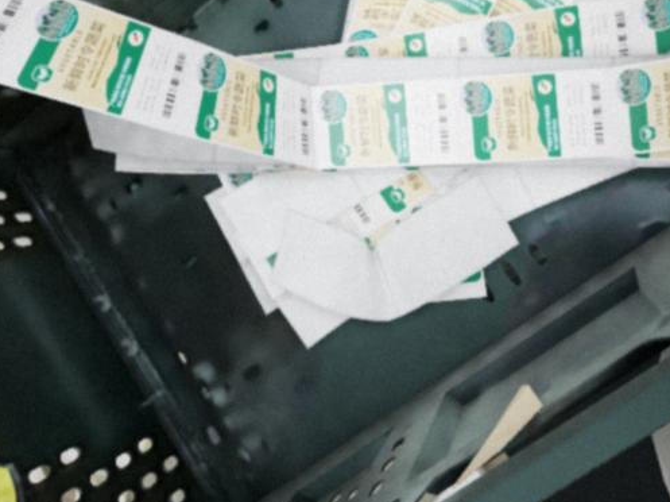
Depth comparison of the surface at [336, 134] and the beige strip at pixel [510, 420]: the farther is the surface at [336, 134].
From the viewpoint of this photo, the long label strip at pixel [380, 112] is 52.8 cm away.
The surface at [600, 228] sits 52.9 cm from the camera.
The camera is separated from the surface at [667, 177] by 51.2 cm.
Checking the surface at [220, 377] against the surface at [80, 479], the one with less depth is the surface at [80, 479].
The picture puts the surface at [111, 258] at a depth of 64.8 cm.
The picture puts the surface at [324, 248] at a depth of 57.7 cm.
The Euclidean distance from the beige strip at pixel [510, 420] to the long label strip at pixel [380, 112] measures 27.3 cm.
